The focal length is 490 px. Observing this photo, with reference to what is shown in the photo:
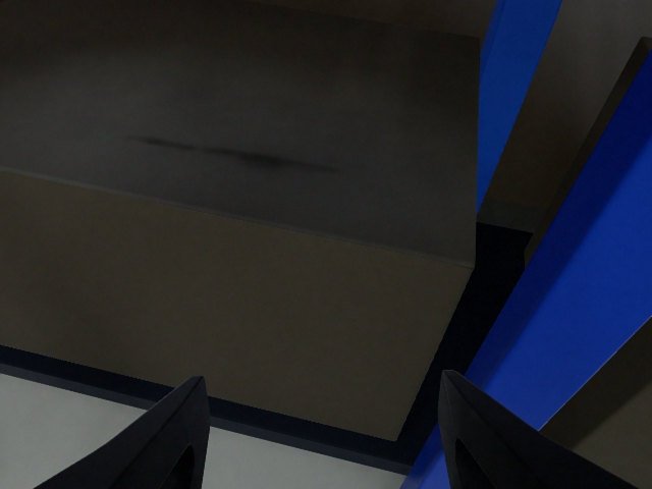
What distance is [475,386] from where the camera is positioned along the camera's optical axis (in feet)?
0.324

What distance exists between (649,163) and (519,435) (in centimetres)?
17.0

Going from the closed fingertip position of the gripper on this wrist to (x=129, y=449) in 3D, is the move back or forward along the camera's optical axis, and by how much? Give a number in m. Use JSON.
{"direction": "back", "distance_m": 0.038}

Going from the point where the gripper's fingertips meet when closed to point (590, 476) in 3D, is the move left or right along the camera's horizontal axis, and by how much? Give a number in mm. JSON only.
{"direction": "right", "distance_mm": 36}

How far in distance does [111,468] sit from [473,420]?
2.36 inches

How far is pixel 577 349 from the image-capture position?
0.297 m

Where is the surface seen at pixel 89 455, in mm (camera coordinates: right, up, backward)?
(-35, -32, -74)

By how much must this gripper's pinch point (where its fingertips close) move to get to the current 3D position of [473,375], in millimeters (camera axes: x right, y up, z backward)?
(118, -70, -279)

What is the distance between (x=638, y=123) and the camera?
0.672 ft

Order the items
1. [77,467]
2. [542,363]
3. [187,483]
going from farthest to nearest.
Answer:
[542,363], [187,483], [77,467]

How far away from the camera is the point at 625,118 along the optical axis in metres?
0.218

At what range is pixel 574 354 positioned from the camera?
0.301m

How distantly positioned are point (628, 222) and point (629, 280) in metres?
0.041

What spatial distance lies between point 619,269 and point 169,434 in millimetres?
234

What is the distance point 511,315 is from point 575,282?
7.2 centimetres

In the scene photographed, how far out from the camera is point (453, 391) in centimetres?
10.0

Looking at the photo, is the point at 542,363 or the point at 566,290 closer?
the point at 566,290

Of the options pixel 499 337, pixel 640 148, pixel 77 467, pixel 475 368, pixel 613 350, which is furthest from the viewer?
pixel 475 368

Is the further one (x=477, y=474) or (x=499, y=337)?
(x=499, y=337)

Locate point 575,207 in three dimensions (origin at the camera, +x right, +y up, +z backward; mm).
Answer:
(128, 19, -254)

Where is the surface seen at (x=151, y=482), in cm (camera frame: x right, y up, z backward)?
(-2.8, -3.8, -7.8)

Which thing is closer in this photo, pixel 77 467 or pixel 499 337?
pixel 77 467

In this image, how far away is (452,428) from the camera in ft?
0.336

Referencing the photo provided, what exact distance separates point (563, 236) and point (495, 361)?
0.115 meters

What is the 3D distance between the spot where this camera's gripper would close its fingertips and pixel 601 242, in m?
0.182

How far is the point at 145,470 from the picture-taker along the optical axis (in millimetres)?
76

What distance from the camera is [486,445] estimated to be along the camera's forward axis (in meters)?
0.083
